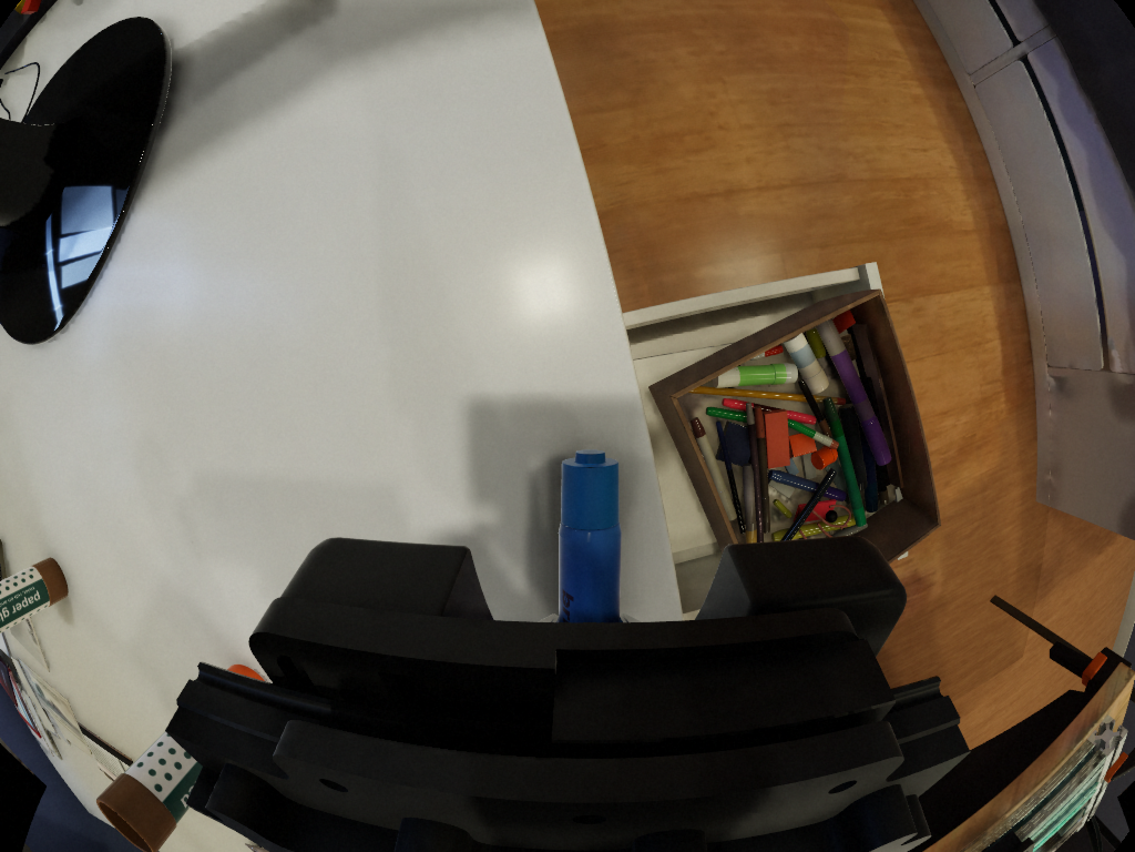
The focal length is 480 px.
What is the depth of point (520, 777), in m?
0.03
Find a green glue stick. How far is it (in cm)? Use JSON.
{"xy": [783, 371], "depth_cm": 39.1}
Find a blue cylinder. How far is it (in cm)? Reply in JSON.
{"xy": [601, 578], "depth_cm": 13.3}
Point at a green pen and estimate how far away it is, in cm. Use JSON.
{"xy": [858, 501], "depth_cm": 40.3}
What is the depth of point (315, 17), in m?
0.13
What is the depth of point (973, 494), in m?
0.90
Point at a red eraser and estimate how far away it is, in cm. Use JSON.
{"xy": [774, 425], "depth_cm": 39.9}
